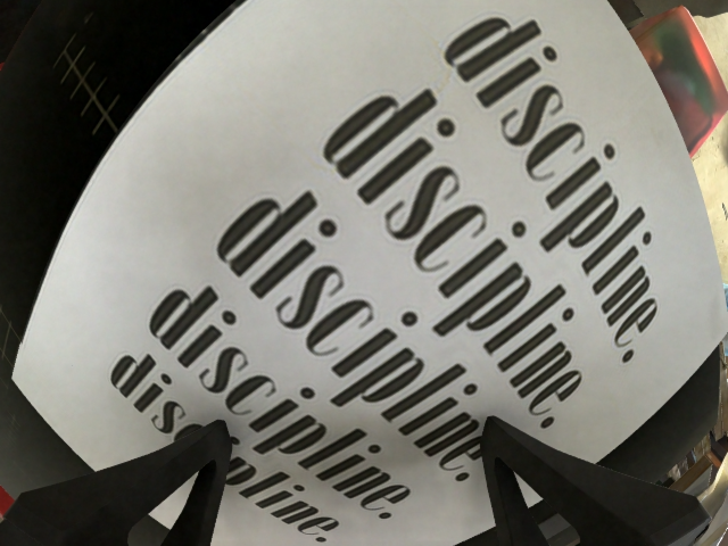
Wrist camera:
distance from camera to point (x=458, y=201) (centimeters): 8.1
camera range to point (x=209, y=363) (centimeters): 9.5
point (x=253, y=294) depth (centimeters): 8.8
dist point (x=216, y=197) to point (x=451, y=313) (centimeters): 7.0
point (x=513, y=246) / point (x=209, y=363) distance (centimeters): 9.5
